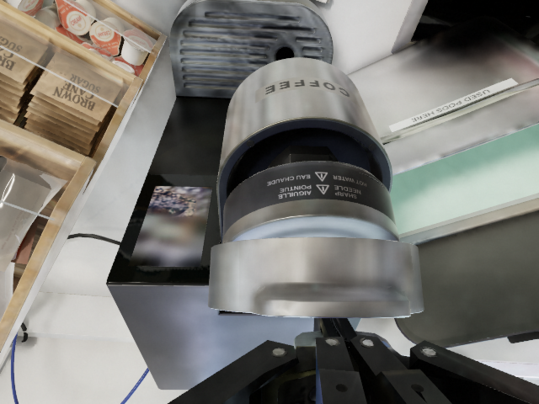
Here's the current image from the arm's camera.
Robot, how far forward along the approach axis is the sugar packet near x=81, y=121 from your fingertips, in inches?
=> 6.9
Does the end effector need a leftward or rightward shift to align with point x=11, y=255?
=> left
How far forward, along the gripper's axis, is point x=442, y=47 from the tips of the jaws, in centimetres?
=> 26.8
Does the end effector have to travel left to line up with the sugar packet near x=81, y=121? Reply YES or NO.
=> YES
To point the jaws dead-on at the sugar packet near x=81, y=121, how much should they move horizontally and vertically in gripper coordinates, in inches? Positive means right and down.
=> -7.8, -4.5
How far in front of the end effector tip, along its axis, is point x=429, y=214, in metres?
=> 0.234
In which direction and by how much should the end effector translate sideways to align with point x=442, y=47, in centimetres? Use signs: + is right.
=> 18.8
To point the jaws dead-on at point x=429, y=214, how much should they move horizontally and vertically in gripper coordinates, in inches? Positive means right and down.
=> 6.5, -0.7
